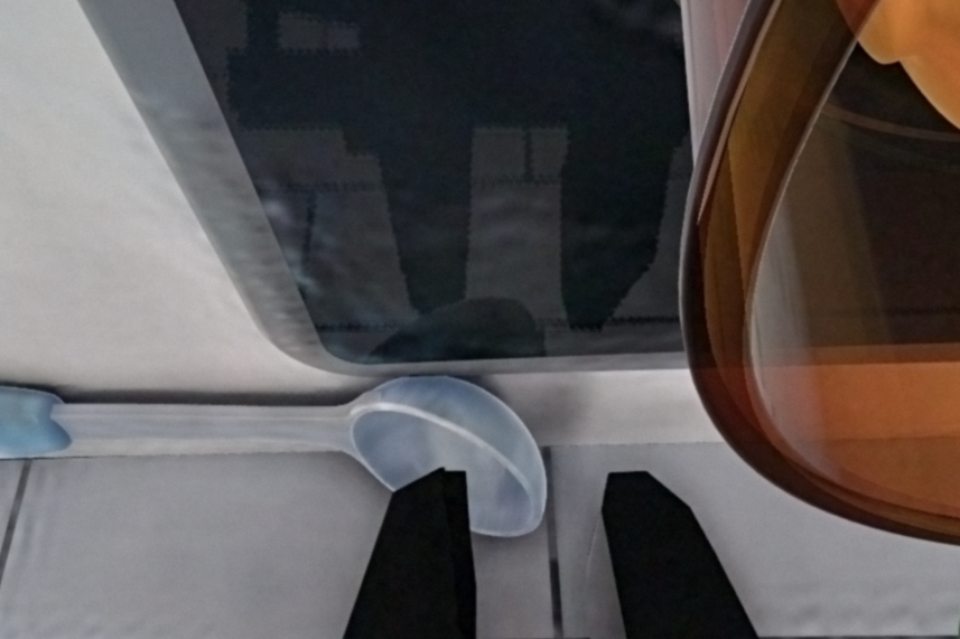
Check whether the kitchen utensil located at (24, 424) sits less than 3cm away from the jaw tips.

No

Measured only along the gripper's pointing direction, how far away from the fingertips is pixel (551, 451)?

~3cm

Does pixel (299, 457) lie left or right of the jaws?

Left

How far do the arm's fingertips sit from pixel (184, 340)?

~6cm

